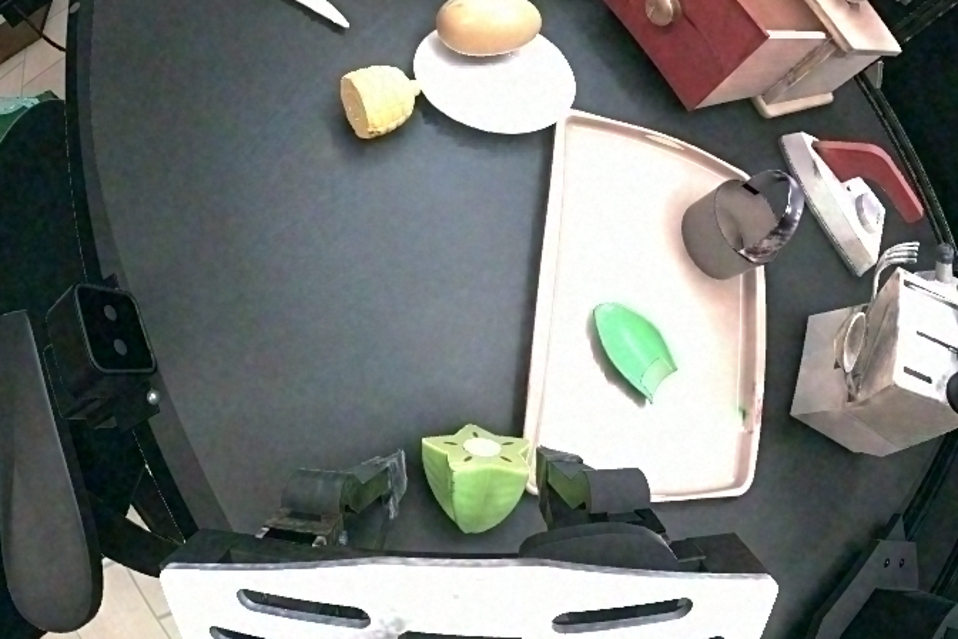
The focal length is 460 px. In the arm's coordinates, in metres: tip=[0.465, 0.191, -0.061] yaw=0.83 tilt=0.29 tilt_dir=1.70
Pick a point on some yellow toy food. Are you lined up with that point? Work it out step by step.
Yellow toy food: pixel (368, 103)
Spot straight below the gripper: (465, 462)
Offset right in the picture ≈ -0.053 m
Offset up in the picture ≈ 0.167 m
Picture right, in the arm's axes = (cos(yaw), sin(yaw)) = (cos(0.83), sin(0.83)) = (0.675, 0.738)
Picture up, in the arm's axes = (-sin(yaw), cos(yaw)) = (-0.738, 0.675)
Move = offset right × picture right + offset up × picture up = -0.053 × (0.675, 0.738) + 0.167 × (-0.738, 0.675) = (-0.159, 0.074) m
New position = tip + move = (0.465, 0.191) + (-0.159, 0.074) = (0.306, 0.265) m
Length of the move = √((-0.159)² + 0.074²) = 0.175 m
Lined up (within 0.02 m)? 0.175 ≥ 0.02, so no
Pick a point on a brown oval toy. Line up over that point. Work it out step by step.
Brown oval toy: pixel (488, 29)
Spot straight below the gripper: (465, 462)
Offset right in the picture ≈ 0.005 m
Offset up in the picture ≈ 0.226 m
Picture right, in the arm's axes = (cos(yaw), sin(yaw)) = (cos(0.83), sin(0.83)) = (0.675, 0.738)
Picture up, in the arm's axes = (-sin(yaw), cos(yaw)) = (-0.738, 0.675)
Move = offset right × picture right + offset up × picture up = 0.005 × (0.675, 0.738) + 0.226 × (-0.738, 0.675) = (-0.163, 0.156) m
New position = tip + move = (0.465, 0.191) + (-0.163, 0.156) = (0.302, 0.347) m
Length of the move = √((-0.163)² + 0.156²) = 0.226 m
Lined up to begin with (within 0.02 m)? 0.226 ≥ 0.02, so no
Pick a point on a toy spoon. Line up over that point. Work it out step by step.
Toy spoon: pixel (847, 348)
Spot straight below the gripper: (465, 462)
Offset right in the picture ≈ 0.206 m
Offset up in the picture ≈ 0.049 m
Picture right, in the arm's axes = (cos(yaw), sin(yaw)) = (cos(0.83), sin(0.83)) = (0.675, 0.738)
Picture up, in the arm's axes = (-sin(yaw), cos(yaw)) = (-0.738, 0.675)
Move = offset right × picture right + offset up × picture up = 0.206 × (0.675, 0.738) + 0.049 × (-0.738, 0.675) = (0.103, 0.185) m
New position = tip + move = (0.465, 0.191) + (0.103, 0.185) = (0.568, 0.376) m
Length of the move = √(0.103² + 0.185²) = 0.212 m
Lined up to begin with (within 0.02 m)? 0.212 ≥ 0.02, so no
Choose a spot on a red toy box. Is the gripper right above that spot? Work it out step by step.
Red toy box: pixel (783, 20)
Spot straight below the gripper: (465, 462)
Offset right in the picture ≈ 0.238 m
Offset up in the picture ≈ 0.306 m
Picture right, in the arm's axes = (cos(yaw), sin(yaw)) = (cos(0.83), sin(0.83)) = (0.675, 0.738)
Picture up, in the arm's axes = (-sin(yaw), cos(yaw)) = (-0.738, 0.675)
Move = offset right × picture right + offset up × picture up = 0.238 × (0.675, 0.738) + 0.306 × (-0.738, 0.675) = (-0.065, 0.382) m
New position = tip + move = (0.465, 0.191) + (-0.065, 0.382) = (0.400, 0.573) m
Length of the move = √((-0.065)² + 0.382²) = 0.387 m
Lined up (within 0.02 m)? 0.387 ≥ 0.02, so no
